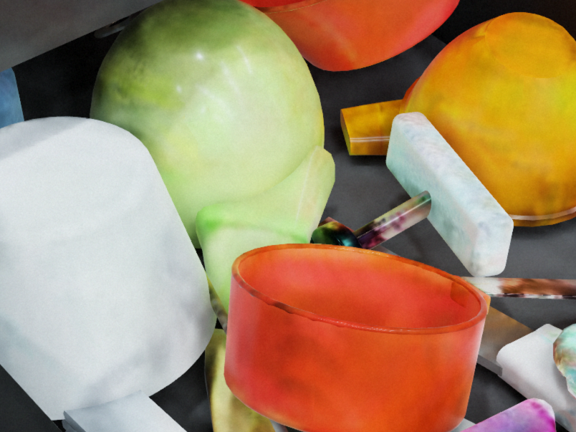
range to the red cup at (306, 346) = 45.0 centimetres
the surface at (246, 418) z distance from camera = 49.5 centimetres
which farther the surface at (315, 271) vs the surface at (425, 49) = The surface at (425, 49)
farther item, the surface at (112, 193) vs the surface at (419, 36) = The surface at (419, 36)
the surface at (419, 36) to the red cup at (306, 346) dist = 16.8 centimetres
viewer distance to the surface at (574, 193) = 55.9 centimetres
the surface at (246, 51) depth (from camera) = 53.8 centimetres
